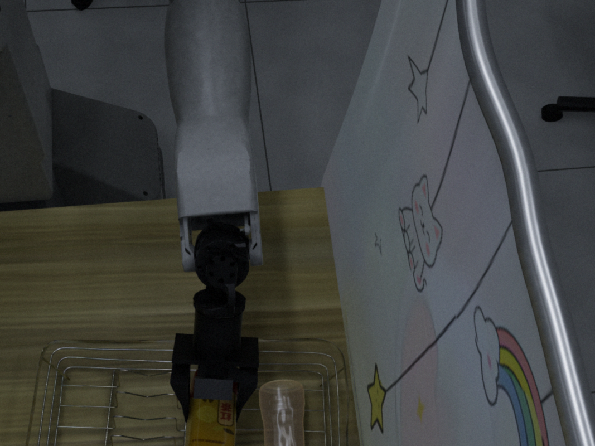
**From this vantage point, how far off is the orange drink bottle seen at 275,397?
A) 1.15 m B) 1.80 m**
A) 1.15 m

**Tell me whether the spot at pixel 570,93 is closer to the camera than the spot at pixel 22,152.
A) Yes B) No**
B) No

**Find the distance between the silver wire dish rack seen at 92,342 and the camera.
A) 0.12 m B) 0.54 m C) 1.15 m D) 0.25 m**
C) 1.15 m

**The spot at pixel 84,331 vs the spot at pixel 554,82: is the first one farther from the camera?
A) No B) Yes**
A) No

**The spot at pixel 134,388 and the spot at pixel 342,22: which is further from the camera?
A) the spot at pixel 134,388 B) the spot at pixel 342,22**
B) the spot at pixel 342,22

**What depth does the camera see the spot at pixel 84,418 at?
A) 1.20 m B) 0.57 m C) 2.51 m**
A) 1.20 m

